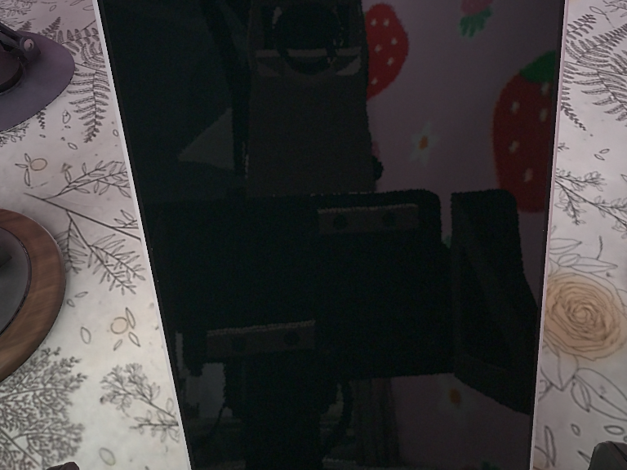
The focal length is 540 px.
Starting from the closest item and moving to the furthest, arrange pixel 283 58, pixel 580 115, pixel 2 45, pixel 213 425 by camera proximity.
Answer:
pixel 283 58
pixel 213 425
pixel 580 115
pixel 2 45

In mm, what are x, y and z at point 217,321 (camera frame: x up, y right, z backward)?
(-16, -17, -98)

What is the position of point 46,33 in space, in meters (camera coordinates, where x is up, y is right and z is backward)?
(0.126, -0.166, -0.337)

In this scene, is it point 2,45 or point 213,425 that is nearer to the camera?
point 213,425

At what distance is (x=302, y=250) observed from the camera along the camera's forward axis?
0.09 metres

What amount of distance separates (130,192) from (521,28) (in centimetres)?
22.1

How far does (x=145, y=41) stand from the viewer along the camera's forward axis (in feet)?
0.27

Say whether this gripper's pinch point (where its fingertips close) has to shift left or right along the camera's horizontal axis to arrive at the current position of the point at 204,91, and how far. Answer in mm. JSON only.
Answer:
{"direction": "left", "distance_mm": 21}

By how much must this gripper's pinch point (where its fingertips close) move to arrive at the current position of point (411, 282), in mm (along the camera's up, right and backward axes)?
(36, 13, 0)

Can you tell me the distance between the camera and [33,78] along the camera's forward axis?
31.2 centimetres

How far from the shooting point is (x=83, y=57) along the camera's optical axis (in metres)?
0.32

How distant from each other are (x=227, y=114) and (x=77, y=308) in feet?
0.59

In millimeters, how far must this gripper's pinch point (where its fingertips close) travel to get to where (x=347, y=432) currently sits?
13

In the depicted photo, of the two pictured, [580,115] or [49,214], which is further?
[580,115]

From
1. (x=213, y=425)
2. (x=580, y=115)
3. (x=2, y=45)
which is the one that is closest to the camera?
(x=213, y=425)

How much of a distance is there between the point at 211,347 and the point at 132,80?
4.8 centimetres

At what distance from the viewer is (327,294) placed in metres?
0.10

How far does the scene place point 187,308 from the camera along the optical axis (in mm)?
97

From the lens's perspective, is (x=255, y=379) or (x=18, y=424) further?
(x=18, y=424)

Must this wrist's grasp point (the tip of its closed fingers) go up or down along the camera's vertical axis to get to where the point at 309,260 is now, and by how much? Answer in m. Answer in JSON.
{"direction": "up", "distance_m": 0.040}

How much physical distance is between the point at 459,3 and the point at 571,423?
177 mm

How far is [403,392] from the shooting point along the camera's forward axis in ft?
0.34

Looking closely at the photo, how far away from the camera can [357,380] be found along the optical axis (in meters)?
0.10

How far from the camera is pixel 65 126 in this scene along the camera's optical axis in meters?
0.29

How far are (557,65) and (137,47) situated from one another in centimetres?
6.5

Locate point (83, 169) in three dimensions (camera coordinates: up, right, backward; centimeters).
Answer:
(3.3, -11.7, -27.5)

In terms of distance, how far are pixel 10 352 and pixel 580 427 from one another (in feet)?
0.73
